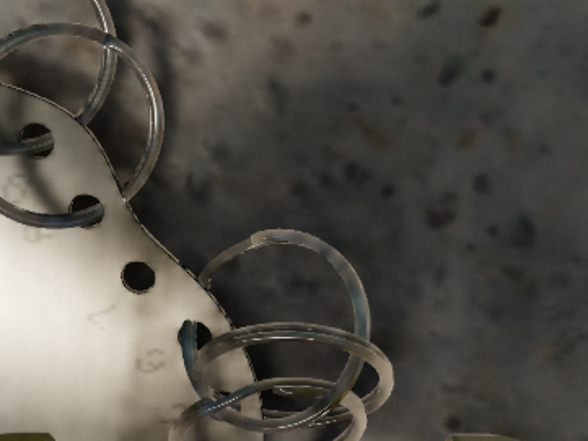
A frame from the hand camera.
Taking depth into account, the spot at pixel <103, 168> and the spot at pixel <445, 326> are 44 millimeters apart.
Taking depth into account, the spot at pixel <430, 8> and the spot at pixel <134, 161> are 38 millimeters apart.
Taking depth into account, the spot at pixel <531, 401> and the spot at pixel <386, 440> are 18 millimeters apart.
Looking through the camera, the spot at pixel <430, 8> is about 97 millimeters away.
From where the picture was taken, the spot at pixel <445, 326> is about 106 millimeters away.
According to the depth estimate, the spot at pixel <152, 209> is 105 millimeters from the camera.
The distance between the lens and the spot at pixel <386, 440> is 110 millimeters.
